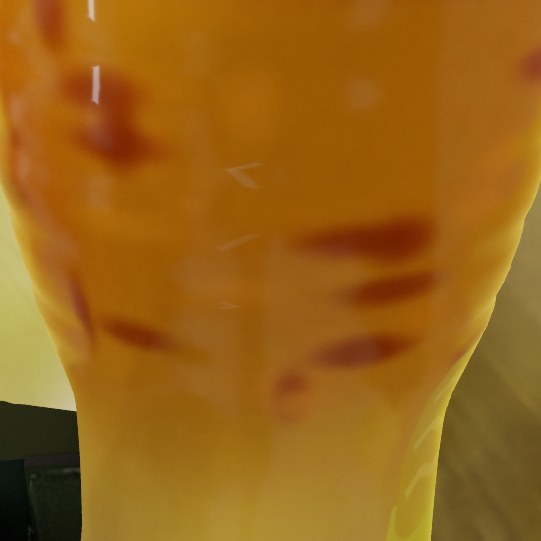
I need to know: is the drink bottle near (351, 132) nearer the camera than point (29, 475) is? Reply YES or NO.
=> YES
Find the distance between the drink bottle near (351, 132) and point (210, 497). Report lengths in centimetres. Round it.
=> 5 centimetres
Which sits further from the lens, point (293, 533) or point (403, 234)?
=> Point (293, 533)
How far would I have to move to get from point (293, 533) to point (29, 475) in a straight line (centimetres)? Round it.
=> 8 centimetres
